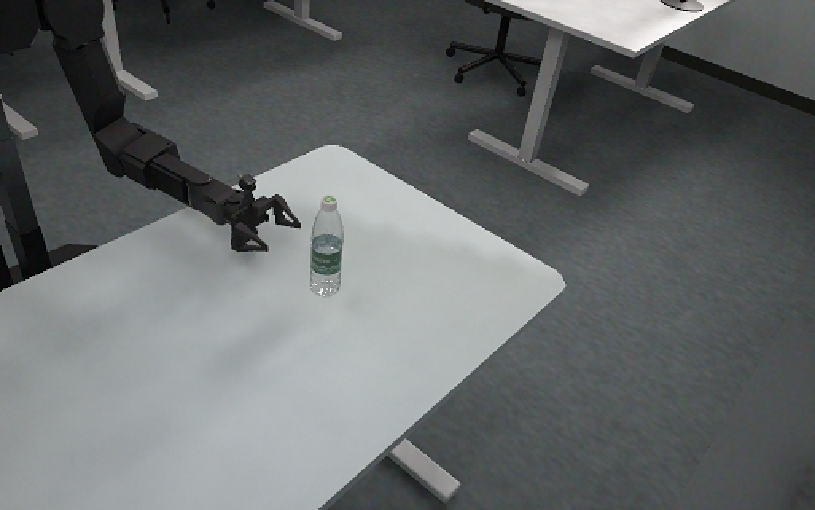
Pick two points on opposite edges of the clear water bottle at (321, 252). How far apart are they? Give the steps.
True size ≈ 6.1 cm
Edges: (310, 252), (342, 252)
Size in pixels = 342 - 310 = 32 px
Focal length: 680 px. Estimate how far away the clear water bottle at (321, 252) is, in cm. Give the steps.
Distance = focal length · true size / size in pixels = 680 · 6.1 / 32 = 129.6 cm
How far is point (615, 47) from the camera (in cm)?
265.1
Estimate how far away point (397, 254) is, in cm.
153.1
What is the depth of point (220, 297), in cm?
136.2
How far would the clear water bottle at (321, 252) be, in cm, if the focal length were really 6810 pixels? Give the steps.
Distance = focal length · true size / size in pixels = 6810 · 6.1 / 32 = 1298.2 cm
